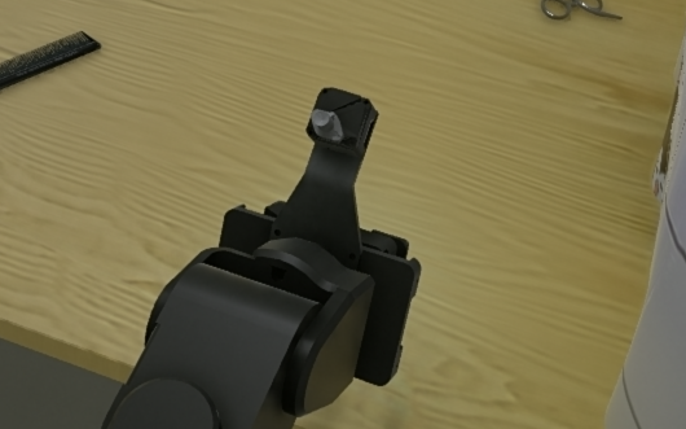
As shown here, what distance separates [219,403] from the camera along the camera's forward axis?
0.453m

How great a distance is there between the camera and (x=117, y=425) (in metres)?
0.439

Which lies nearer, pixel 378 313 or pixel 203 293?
pixel 203 293

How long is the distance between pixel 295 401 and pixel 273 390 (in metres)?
0.015

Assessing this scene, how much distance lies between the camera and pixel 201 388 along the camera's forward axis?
0.446 m

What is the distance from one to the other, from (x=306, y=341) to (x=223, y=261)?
72mm

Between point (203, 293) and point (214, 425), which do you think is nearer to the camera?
point (214, 425)

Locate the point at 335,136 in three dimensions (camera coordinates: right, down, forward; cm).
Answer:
(-0.3, -3.6, 53.2)

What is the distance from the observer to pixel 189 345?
0.467m

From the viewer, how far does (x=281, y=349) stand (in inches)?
18.24

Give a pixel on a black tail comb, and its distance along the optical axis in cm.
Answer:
(53,56), 86.9 cm

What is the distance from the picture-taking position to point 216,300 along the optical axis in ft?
1.568

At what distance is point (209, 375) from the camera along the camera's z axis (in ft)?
1.508

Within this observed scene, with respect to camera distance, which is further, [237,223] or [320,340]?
[237,223]

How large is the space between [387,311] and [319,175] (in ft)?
0.242

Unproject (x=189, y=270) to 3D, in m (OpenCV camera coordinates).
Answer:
(-0.067, 0.024, 0.491)

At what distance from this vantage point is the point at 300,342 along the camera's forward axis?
475mm

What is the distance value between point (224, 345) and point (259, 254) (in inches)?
2.57
